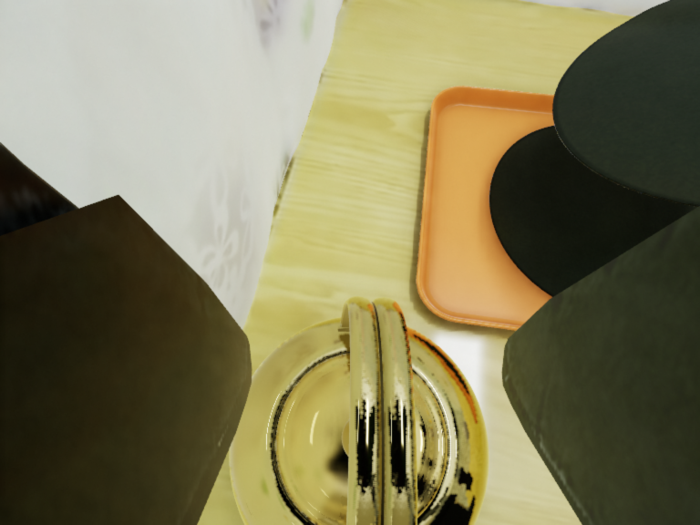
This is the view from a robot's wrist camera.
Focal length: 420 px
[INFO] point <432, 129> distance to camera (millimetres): 352
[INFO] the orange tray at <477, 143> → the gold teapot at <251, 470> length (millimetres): 303
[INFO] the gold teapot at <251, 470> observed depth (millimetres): 182
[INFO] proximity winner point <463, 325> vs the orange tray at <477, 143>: point <463, 325>
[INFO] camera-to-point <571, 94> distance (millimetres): 255
